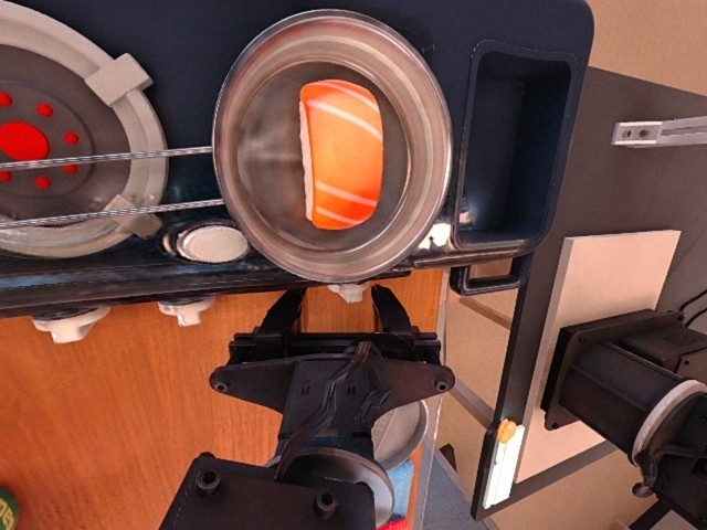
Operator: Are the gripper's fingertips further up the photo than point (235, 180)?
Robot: no
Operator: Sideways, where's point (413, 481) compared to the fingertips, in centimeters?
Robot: right 7.1 cm
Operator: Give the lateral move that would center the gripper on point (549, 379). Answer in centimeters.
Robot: right 23.3 cm
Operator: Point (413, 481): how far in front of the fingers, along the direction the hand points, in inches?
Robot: 1.6 in
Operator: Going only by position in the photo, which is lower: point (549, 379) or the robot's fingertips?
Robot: point (549, 379)
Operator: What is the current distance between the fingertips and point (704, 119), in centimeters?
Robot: 34.3 cm
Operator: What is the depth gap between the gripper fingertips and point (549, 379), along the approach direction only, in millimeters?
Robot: 107 mm
